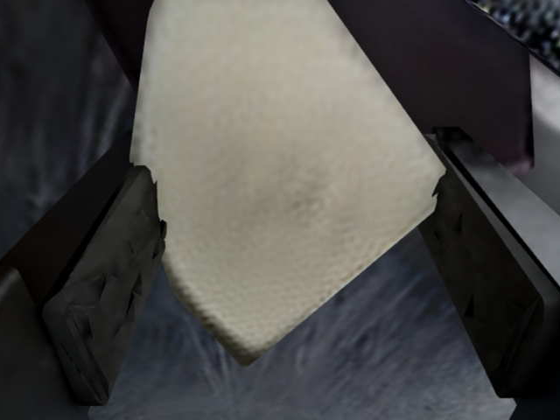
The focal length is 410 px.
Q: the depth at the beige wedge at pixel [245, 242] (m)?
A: roughly 0.067 metres
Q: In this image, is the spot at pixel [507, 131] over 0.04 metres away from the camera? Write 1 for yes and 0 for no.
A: 1
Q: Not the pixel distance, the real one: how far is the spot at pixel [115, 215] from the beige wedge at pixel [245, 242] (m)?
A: roughly 0.023 metres
